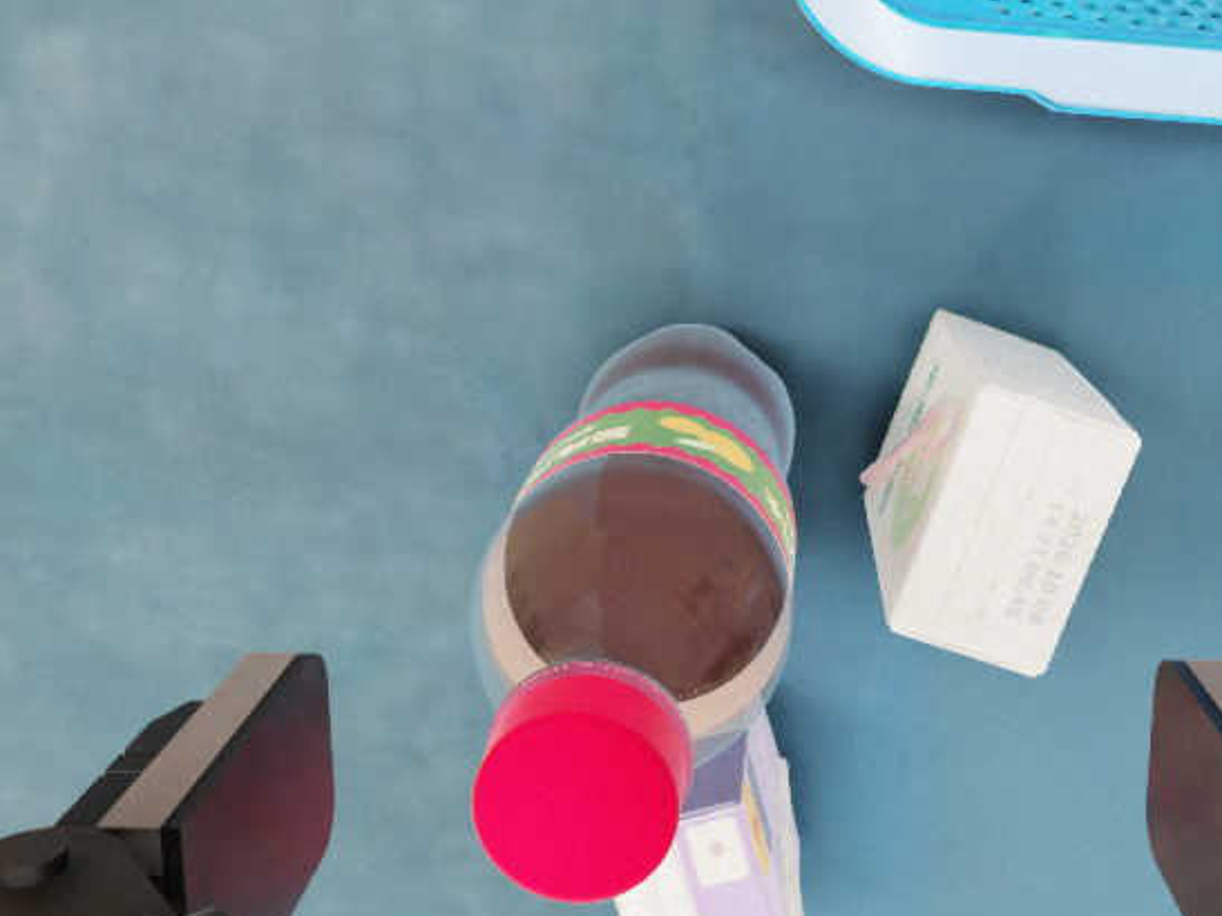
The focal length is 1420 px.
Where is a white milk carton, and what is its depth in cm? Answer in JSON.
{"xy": [968, 447], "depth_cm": 32.9}
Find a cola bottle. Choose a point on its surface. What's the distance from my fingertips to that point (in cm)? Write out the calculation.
Where the fingertips would meet: at (741, 716), depth: about 15.3 cm
Cola bottle: at (657, 434), depth: about 29.3 cm
Ahead = object depth - fingertip depth = 29.3 - 15.3 = 14.0 cm
Right of the fingertips: about -1.8 cm
Down from the fingertips: about -2.5 cm
Straight-line distance = sqrt(ahead^2 + right^2 + down^2) = sqrt(14.0^2 + (-1.8)^2 + (-2.5)^2) = 14.3 cm
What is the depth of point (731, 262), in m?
0.429
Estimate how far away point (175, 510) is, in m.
0.451
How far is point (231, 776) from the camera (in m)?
0.119
